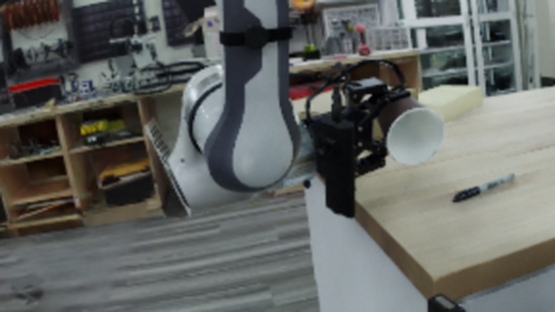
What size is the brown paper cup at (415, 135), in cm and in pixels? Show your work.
Real span ≈ 9.6 cm
Edges: (402, 98), (424, 161)
Span in the image = √((424 - 402)² + (161 - 98)²) = 67 px
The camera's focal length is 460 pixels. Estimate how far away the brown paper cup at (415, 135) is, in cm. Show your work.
Depth = focal length × real span / span in the image = 460 × 9.6 / 67 = 65.9 cm
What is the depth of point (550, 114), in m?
0.96
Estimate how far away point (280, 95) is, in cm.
42.8
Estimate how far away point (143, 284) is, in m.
2.27
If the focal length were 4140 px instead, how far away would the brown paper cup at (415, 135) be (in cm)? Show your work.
Depth = focal length × real span / span in the image = 4140 × 9.6 / 67 = 593.2 cm
